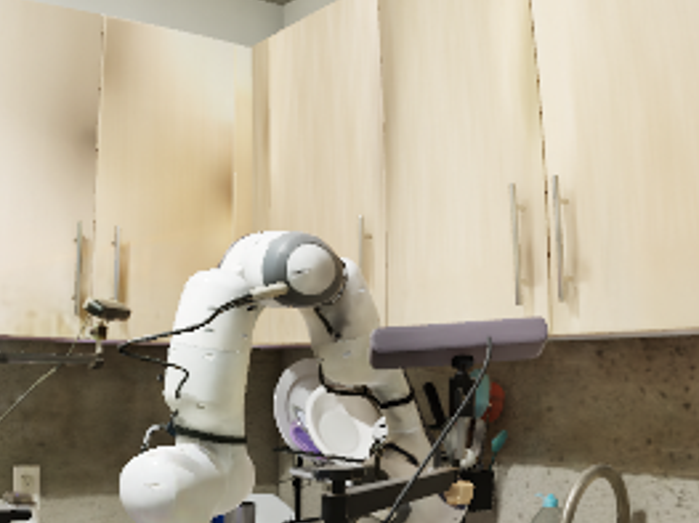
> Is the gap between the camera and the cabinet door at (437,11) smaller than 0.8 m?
No.
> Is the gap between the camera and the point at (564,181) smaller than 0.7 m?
No.
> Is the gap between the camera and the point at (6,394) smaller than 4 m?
Yes.
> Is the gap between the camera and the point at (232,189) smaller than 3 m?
Yes.
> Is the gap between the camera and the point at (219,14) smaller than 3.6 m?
Yes.
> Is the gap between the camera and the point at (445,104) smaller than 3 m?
Yes.
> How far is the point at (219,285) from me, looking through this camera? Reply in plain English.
Its depth is about 1.12 m.
